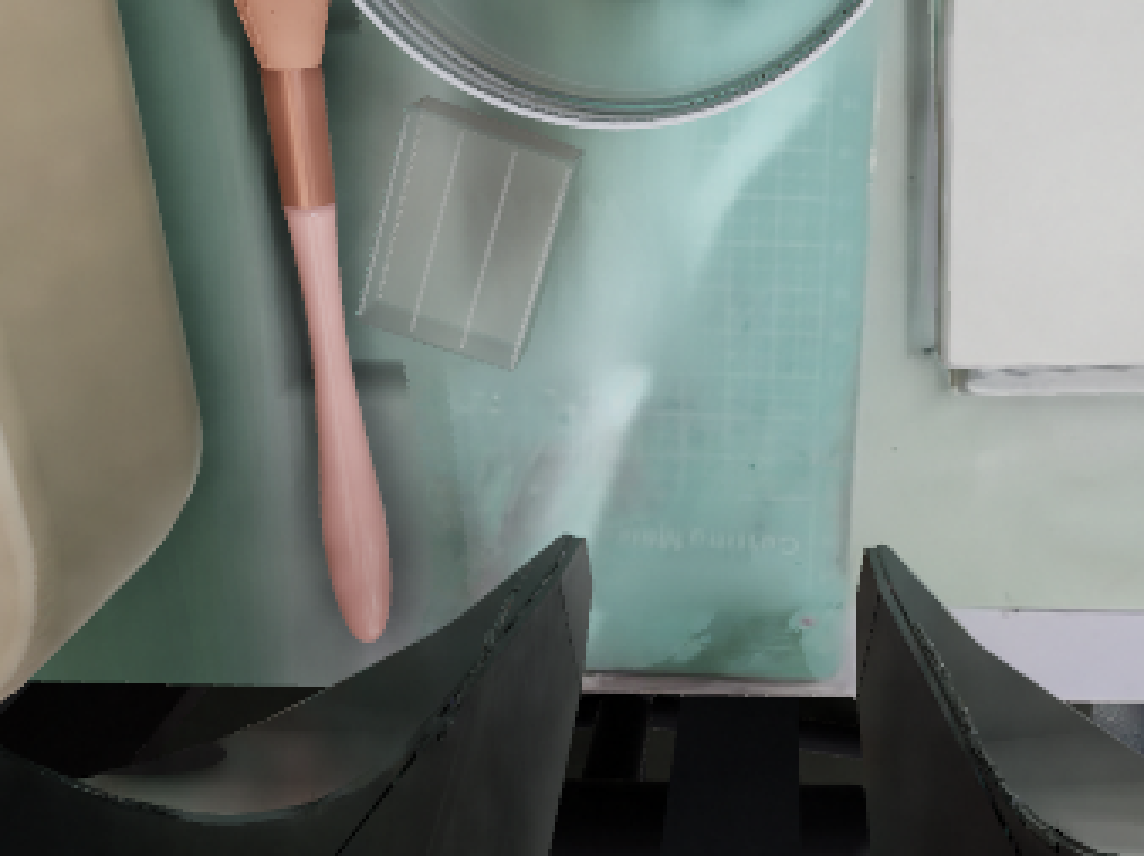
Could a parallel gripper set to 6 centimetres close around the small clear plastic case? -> yes
